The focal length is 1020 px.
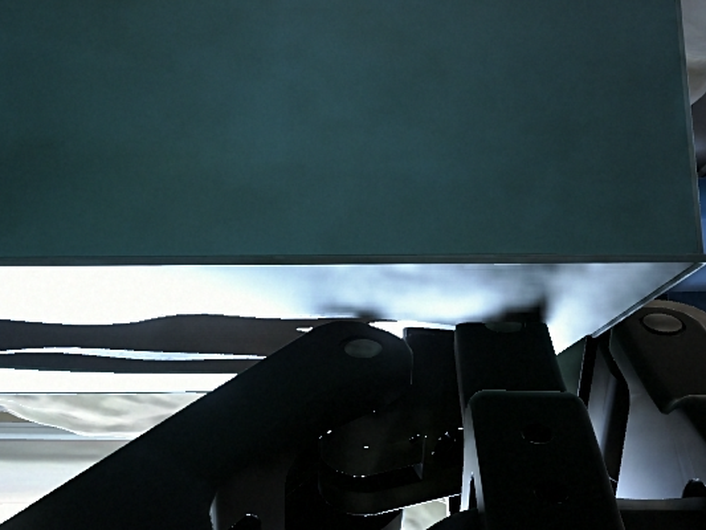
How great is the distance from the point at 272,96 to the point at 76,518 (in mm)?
44

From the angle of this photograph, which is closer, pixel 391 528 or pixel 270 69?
pixel 270 69

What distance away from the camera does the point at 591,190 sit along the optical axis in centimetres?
9.7

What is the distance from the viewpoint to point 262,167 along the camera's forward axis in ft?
0.319

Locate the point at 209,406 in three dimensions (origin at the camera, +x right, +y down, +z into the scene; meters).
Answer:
(-0.015, 0.015, 0.110)

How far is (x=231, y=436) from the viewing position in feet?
0.346

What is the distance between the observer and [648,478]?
117 millimetres

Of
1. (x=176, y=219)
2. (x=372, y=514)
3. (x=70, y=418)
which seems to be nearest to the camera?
(x=176, y=219)

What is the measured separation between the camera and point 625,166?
9.8 cm

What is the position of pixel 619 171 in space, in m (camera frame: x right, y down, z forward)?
(0.025, -0.009, 0.098)

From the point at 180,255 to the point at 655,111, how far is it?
0.047 meters

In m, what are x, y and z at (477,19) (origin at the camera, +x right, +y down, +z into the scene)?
(0.012, -0.024, 0.101)

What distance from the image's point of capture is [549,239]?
0.096 m

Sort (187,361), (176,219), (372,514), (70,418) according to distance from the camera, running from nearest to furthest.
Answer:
(176,219) → (372,514) → (187,361) → (70,418)

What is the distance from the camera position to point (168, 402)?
96.6 cm

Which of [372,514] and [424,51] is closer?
[424,51]

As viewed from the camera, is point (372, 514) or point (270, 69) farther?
point (372, 514)

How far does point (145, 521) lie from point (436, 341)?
0.053 meters

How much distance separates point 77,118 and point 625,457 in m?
0.075

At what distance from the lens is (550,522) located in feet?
0.287

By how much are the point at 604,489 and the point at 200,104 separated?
5.2cm

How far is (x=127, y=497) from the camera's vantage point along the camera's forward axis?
0.096 metres

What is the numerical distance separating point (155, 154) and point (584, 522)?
0.169 feet
